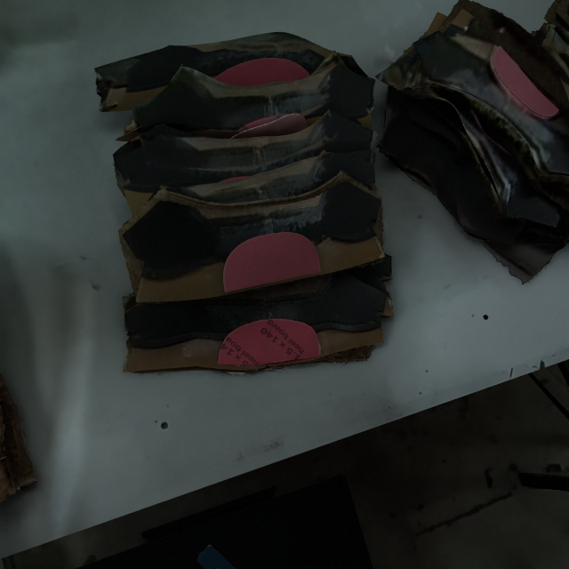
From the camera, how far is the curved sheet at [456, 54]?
2.6 feet
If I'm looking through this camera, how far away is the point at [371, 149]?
2.4 feet
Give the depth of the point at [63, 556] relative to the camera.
4.0 feet
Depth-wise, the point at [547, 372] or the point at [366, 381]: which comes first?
The point at [366, 381]
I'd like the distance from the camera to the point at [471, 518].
4.7 feet
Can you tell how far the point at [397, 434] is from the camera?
4.7 feet
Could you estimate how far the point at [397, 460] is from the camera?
4.7 feet
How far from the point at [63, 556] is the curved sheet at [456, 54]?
4.4 feet
